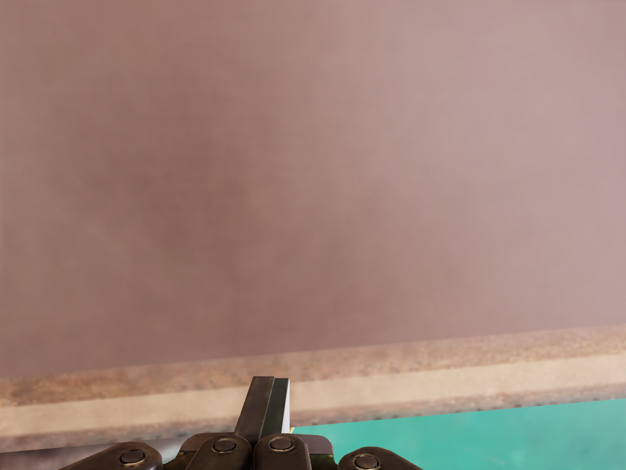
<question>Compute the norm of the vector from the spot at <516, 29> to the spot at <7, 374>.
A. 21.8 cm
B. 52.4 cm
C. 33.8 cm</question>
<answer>A</answer>
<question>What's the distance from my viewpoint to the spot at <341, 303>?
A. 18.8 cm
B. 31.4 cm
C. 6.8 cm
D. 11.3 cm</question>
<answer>A</answer>
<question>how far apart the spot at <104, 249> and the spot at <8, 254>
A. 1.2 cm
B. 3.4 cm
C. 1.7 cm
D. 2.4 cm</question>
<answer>B</answer>
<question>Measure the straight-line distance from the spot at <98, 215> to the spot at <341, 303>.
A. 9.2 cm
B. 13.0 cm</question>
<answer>A</answer>
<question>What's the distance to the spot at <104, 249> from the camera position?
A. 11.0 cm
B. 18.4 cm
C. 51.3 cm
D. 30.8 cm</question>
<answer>B</answer>
